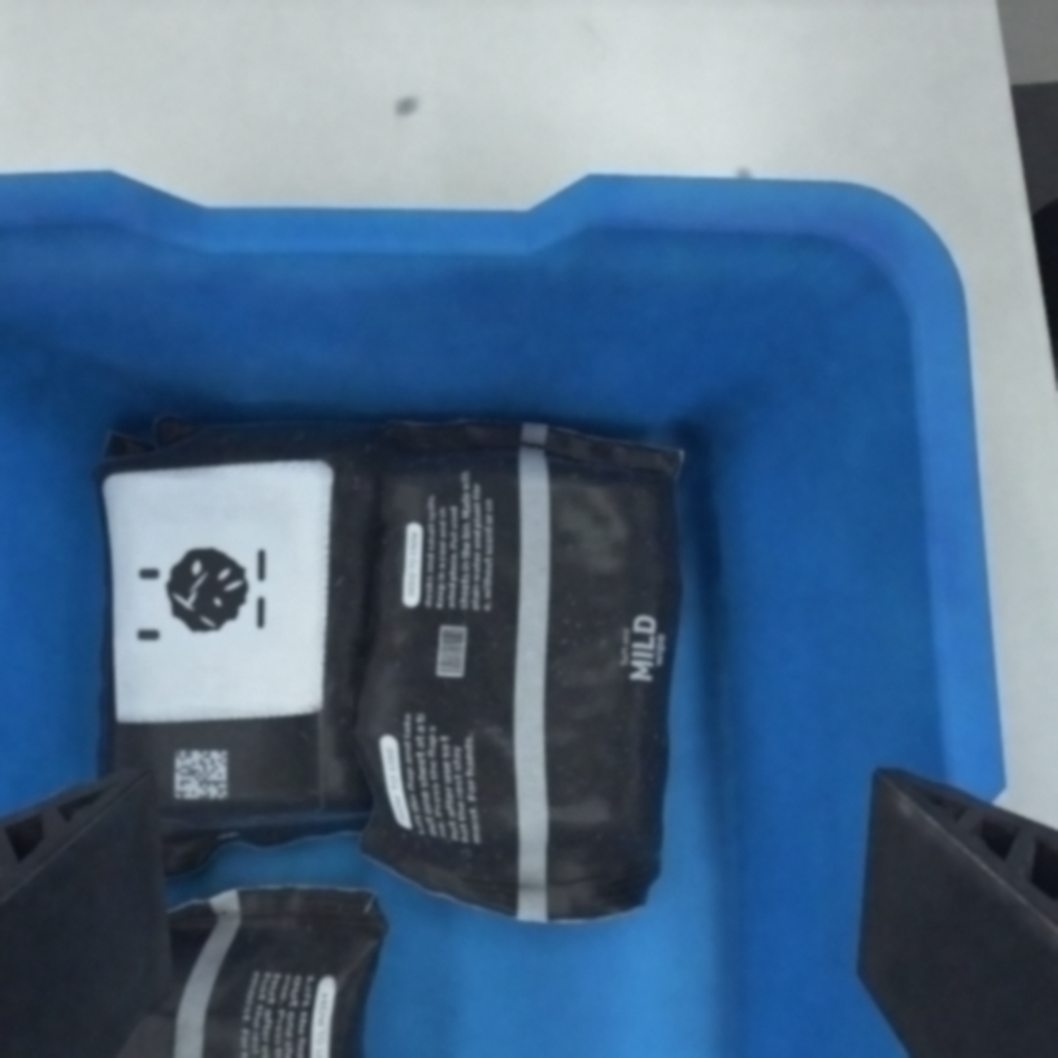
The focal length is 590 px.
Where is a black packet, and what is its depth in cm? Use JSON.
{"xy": [544, 701], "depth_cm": 14.6}
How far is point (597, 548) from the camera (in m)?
0.150
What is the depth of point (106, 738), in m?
0.152
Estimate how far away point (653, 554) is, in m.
0.153
